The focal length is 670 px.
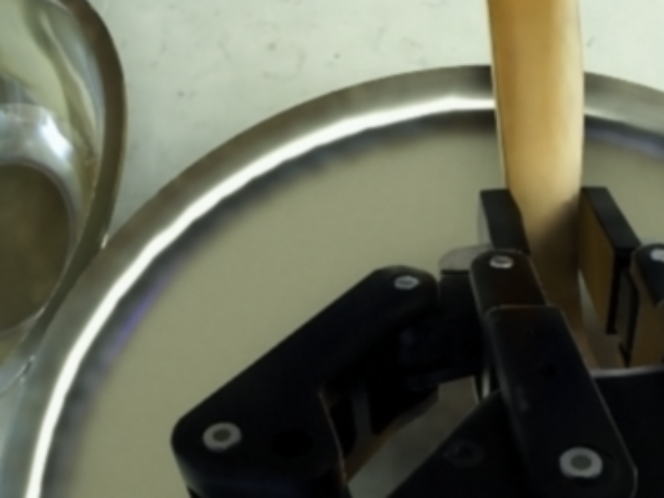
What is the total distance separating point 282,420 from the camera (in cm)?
9.0

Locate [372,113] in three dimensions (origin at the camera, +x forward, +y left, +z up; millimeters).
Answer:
(185, -11, 38)

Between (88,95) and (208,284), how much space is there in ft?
0.392

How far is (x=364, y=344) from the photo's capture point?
0.350ft

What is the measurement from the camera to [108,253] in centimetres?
17.8

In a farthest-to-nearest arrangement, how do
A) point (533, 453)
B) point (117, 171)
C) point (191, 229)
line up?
point (117, 171), point (191, 229), point (533, 453)

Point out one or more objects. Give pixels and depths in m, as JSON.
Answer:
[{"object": "wooden spoon", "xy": [543, 131], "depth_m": 0.160}]

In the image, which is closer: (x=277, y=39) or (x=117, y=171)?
(x=117, y=171)

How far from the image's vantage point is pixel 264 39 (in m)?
0.313

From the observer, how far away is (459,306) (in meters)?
0.121

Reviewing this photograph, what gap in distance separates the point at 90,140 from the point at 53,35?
0.049 meters

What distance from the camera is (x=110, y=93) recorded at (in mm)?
218

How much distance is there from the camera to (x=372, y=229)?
0.716 ft

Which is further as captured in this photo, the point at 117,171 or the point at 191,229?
the point at 117,171

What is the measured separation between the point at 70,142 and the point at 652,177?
0.804 ft

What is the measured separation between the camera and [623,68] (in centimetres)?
28.8

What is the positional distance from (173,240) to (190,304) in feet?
0.075

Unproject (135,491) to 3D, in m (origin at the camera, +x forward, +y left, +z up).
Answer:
(0.194, 0.062, -0.075)
